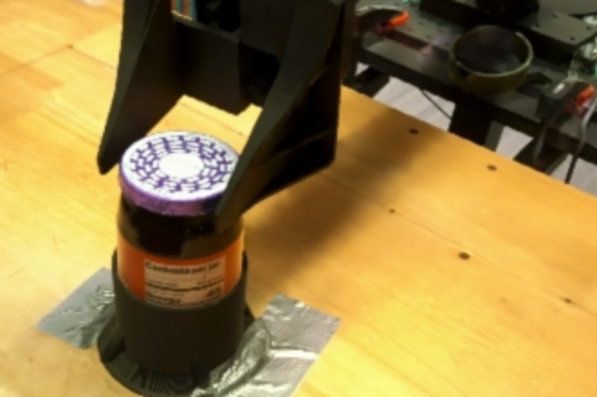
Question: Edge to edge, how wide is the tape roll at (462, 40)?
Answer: Just about 0.09 m.

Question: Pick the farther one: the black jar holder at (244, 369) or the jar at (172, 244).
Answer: That's the black jar holder.

